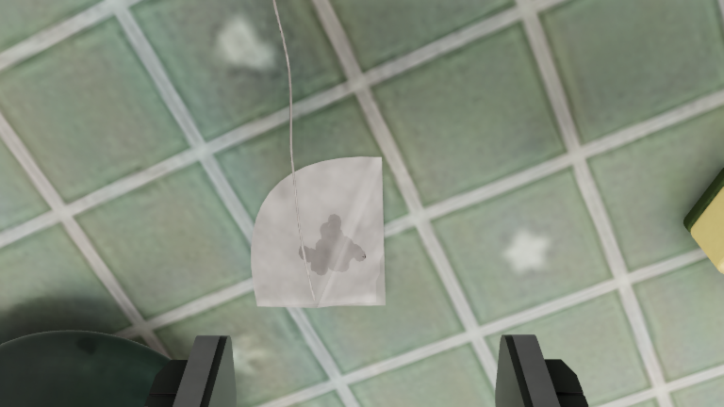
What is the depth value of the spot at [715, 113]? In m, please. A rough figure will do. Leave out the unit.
0.22

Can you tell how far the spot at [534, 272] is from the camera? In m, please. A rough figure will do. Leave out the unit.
0.25

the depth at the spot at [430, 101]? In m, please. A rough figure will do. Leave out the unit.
0.22

